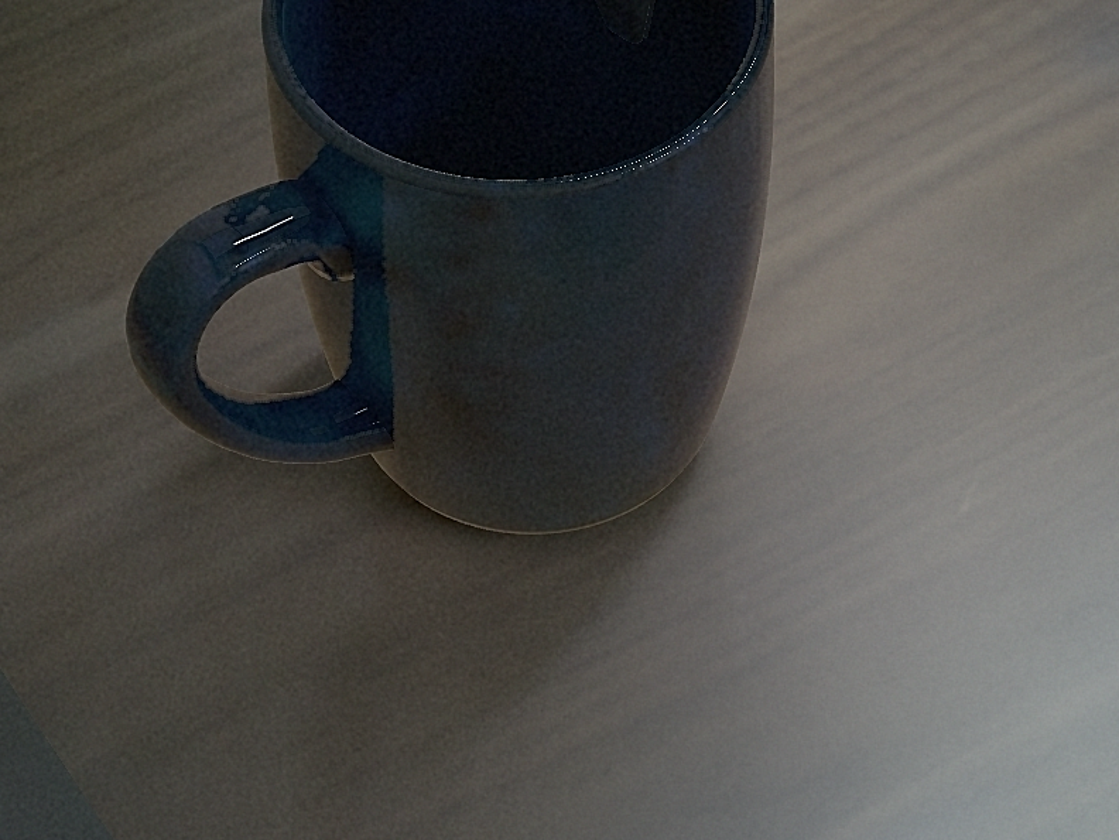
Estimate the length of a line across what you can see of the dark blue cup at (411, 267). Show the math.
Real span ≈ 10.5 cm
Endpoints: (144, 267), (756, 267)
Span in the image = 756 − 144 = 612 px
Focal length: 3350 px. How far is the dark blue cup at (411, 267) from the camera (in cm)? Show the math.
Distance from the camera = focal length × real span / span in the image = 3350 × 10.5 / 612 = 57.5 cm
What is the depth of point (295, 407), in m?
0.583
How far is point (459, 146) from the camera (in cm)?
62.6
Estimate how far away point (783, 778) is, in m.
0.583
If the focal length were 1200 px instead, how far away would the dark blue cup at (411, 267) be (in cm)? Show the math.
Distance from the camera = focal length × real span / span in the image = 1200 × 10.5 / 612 = 20.6 cm
